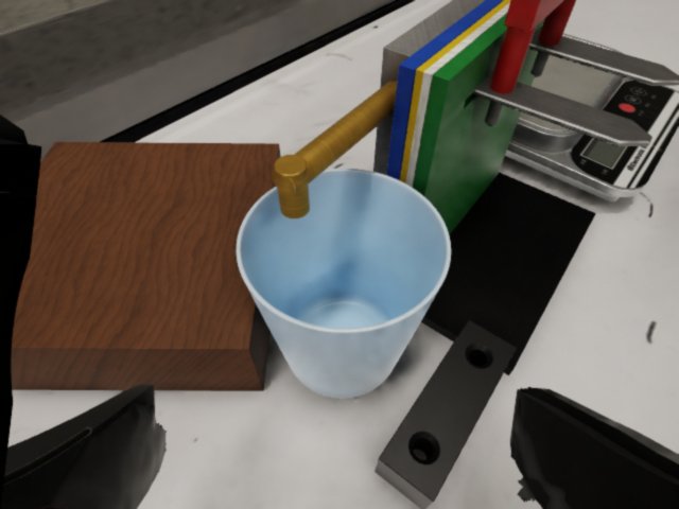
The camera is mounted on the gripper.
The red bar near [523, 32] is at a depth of 5.5 inches.
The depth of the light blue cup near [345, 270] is 8.5 inches.
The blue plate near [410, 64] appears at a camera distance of 5.5 inches.
